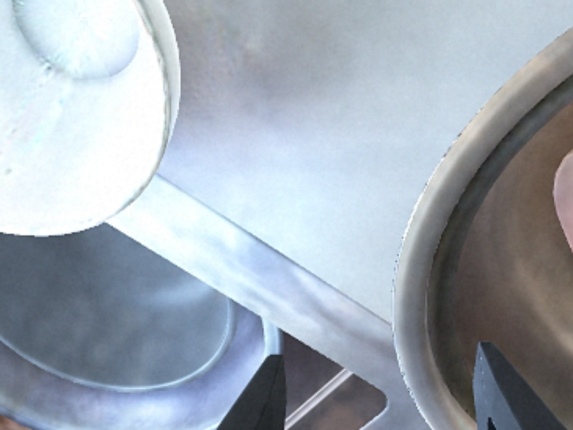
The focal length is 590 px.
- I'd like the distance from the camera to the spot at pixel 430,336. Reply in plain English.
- The camera sees the spot at pixel 430,336 at a depth of 8.5 inches.
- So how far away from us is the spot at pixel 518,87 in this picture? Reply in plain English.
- Measured from the camera, the spot at pixel 518,87 is 5.8 inches away.
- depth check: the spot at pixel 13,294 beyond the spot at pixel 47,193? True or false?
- true
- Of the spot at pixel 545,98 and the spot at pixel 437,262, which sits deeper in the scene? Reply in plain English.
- In terms of distance to the camera, between the spot at pixel 545,98 and the spot at pixel 437,262 the larger belongs to the spot at pixel 437,262.
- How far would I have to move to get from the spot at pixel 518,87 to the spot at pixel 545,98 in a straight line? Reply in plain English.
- Taking depth into account, the spot at pixel 518,87 and the spot at pixel 545,98 are 0.5 inches apart.
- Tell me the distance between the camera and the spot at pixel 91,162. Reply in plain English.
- The camera sees the spot at pixel 91,162 at a depth of 10.4 inches.
